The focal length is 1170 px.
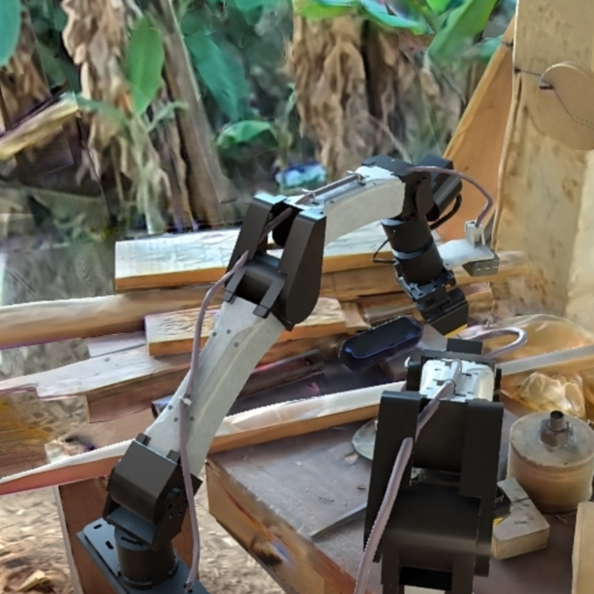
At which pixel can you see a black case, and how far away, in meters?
[391,341], 1.601 meters

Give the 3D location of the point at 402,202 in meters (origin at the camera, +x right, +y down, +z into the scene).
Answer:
(0.130, -0.117, 1.435)

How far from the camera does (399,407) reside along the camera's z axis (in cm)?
85.8

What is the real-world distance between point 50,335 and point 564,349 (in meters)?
0.709

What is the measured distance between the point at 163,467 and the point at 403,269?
1.559ft

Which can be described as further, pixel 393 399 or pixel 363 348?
pixel 363 348

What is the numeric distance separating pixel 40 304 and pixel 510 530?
72.3cm

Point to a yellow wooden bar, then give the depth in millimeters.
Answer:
(591, 526), 1287 millimeters

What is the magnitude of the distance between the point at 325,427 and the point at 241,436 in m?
0.112

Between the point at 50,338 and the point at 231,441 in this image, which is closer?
the point at 231,441

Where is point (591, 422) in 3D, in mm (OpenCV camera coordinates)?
(412, 176, 1636)

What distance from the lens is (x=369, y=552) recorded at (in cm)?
82.4

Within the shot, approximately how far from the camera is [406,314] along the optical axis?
1.672 metres

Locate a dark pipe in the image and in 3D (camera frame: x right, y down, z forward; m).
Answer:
[282, 376], at (-0.019, 0.107, 1.575)

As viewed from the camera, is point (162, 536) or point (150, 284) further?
point (150, 284)

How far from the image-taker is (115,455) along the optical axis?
145.2cm

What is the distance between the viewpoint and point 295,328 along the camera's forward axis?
5.249 feet

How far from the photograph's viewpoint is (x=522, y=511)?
1.336 meters

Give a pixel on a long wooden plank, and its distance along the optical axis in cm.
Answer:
(15, 323), 160.9 cm

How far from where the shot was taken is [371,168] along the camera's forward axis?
143.8 centimetres

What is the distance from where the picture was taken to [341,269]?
1683mm
